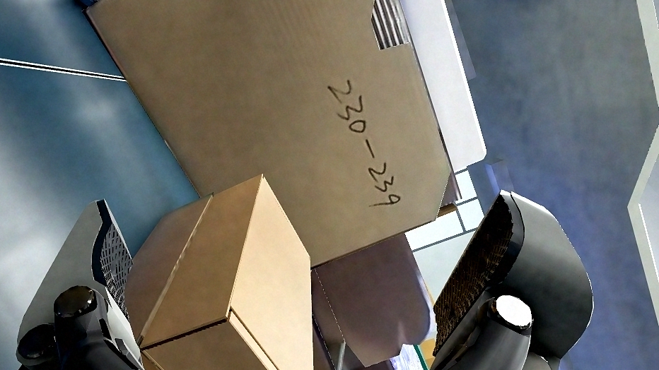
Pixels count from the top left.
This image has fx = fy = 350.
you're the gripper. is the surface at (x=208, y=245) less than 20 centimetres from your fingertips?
yes
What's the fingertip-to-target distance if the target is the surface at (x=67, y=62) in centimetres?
31.1 centimetres
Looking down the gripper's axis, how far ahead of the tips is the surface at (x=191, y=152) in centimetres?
25.0 centimetres
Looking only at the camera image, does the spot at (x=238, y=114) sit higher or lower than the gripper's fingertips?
higher
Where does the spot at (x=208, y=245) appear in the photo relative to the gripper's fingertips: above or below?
below
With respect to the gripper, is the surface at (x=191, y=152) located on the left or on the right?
left
